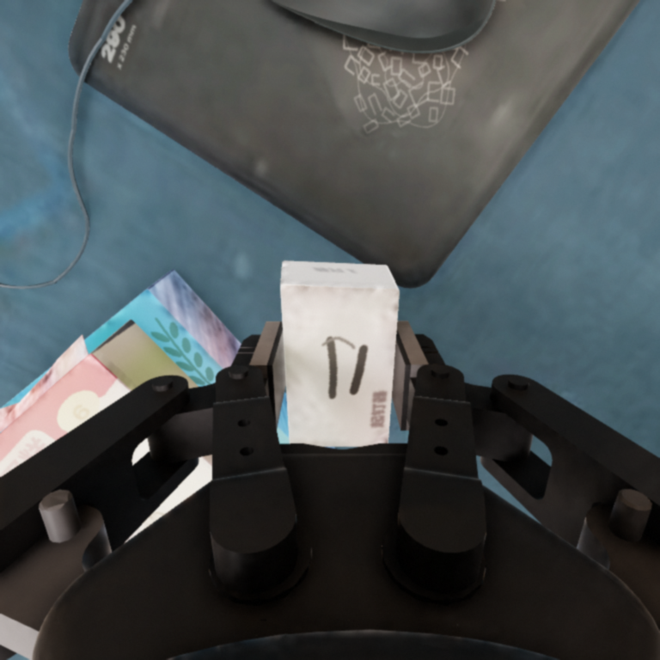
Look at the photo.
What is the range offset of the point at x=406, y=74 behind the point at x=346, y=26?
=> 32 millimeters
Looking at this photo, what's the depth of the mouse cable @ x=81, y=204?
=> 250 millimeters
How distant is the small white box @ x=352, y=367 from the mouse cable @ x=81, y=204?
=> 201 millimeters
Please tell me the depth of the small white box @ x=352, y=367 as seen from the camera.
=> 143 millimeters
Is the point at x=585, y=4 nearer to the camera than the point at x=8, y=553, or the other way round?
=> the point at x=8, y=553
